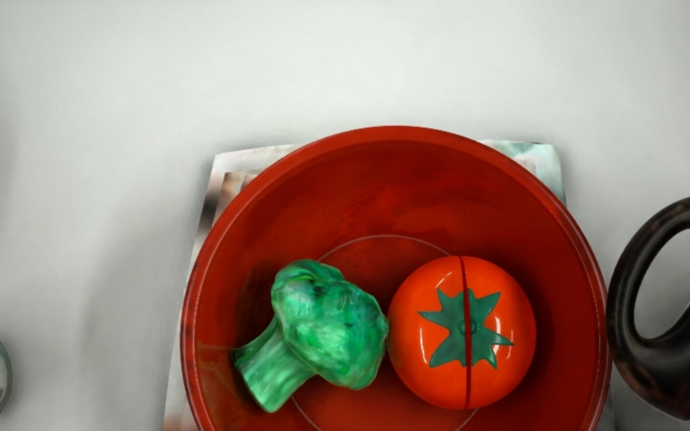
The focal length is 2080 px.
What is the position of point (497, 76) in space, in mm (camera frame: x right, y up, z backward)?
(63, 57, -859)

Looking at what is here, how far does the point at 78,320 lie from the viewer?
842 mm

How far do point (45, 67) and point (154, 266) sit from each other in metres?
0.093

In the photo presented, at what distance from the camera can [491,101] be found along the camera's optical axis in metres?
0.858

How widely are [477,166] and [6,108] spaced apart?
0.651ft

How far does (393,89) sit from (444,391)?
138mm

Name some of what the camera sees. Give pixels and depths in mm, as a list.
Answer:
- green broccoli toy (292, 269): 791 mm
- red tomato toy (433, 306): 789 mm
- black cooking pot (645, 363): 740 mm

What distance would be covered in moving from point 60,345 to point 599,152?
23.5 cm

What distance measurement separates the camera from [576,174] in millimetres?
857

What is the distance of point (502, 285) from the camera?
795 millimetres

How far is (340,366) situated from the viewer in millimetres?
781

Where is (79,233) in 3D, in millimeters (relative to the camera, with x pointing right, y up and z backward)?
(-108, -7, -845)

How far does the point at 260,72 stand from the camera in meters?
0.855

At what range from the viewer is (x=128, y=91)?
851mm

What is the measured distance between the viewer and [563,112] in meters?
0.859
